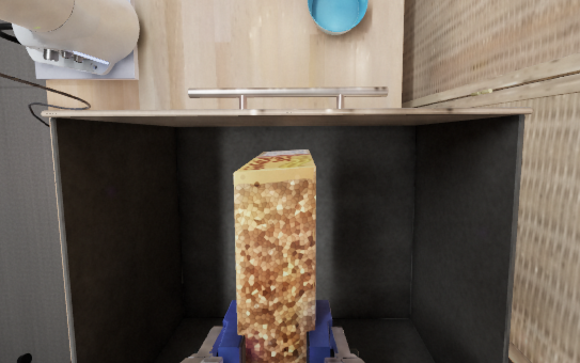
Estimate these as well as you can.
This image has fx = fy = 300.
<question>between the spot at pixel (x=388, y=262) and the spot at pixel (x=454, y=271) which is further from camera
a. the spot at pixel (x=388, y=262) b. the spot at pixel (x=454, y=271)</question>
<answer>a</answer>
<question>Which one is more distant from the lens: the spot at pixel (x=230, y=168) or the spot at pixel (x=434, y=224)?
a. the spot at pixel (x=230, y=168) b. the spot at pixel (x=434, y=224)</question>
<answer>a</answer>
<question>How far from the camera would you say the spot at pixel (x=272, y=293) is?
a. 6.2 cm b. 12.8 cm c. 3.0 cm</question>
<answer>b</answer>
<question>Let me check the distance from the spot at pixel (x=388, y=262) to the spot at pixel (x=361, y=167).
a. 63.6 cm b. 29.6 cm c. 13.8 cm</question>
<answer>c</answer>
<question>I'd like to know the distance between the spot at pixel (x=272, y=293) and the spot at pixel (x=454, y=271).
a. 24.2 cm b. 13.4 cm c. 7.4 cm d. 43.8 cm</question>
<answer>a</answer>
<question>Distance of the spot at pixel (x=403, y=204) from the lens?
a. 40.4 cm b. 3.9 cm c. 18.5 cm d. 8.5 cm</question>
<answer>a</answer>
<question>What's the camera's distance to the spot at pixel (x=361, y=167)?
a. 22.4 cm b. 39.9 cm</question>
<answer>b</answer>
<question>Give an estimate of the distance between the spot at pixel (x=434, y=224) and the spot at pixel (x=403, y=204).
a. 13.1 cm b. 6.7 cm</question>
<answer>b</answer>
